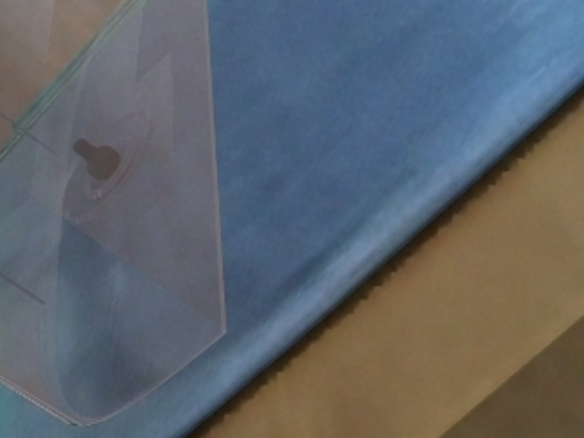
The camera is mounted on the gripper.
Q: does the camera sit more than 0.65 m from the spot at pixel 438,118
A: No.
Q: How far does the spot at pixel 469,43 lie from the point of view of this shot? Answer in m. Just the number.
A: 0.269
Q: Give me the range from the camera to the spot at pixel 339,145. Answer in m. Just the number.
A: 0.284
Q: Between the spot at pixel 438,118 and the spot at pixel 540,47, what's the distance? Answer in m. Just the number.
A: 0.023
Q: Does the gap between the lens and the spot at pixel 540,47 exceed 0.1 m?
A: Yes.
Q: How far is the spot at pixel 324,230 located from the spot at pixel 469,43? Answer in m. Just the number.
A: 0.044
